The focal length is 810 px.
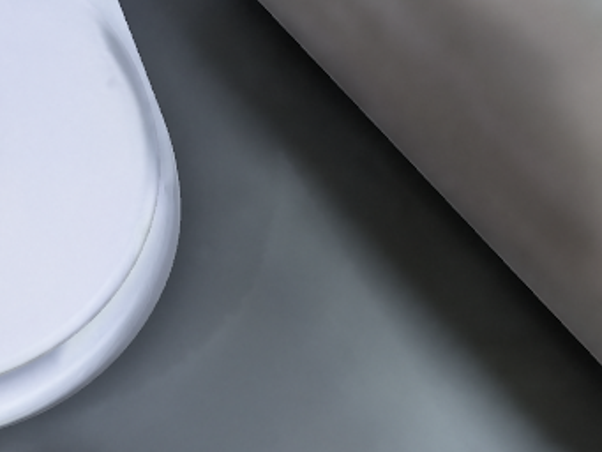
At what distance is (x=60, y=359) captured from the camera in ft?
0.758

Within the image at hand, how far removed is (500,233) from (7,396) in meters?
0.166

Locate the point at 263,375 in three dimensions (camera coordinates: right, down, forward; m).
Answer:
(-0.012, 0.048, 0.260)

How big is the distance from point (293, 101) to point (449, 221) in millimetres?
76

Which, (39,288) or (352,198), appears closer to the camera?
(39,288)

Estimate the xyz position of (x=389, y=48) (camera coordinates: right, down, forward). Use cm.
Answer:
(2.9, -5.8, 26.9)

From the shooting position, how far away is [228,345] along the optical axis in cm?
26.3

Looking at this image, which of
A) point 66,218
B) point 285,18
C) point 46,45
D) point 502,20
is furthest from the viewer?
point 285,18

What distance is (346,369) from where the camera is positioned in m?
0.265

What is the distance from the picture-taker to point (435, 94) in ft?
0.859

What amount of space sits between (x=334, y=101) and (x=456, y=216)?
2.58 inches

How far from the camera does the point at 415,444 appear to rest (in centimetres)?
25.7

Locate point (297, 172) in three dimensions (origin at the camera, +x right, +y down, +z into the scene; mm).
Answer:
(-1, -20, 300)

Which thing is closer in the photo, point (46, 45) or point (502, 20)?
point (502, 20)

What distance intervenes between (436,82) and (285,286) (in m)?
0.084

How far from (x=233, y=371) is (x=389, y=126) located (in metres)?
0.107

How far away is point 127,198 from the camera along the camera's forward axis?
0.243 meters

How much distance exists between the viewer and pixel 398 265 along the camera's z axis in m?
0.287

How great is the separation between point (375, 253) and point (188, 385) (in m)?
0.081

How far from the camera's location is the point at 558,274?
0.262 meters

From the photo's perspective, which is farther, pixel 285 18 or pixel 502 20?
pixel 285 18

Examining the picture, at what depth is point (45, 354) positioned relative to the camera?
0.740 ft

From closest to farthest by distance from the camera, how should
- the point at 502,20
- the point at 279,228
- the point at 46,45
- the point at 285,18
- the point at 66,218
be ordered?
the point at 502,20 → the point at 66,218 → the point at 46,45 → the point at 279,228 → the point at 285,18
